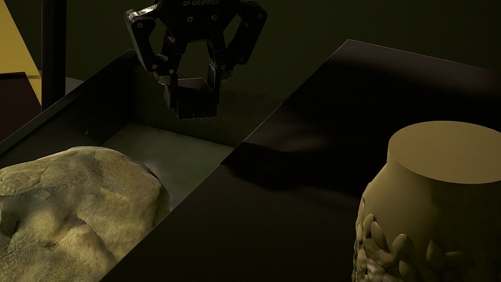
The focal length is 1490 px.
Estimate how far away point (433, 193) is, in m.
1.065
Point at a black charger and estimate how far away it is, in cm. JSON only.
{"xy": [196, 101], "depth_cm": 144.1}
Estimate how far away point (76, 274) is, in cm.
139.0
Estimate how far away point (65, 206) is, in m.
1.471
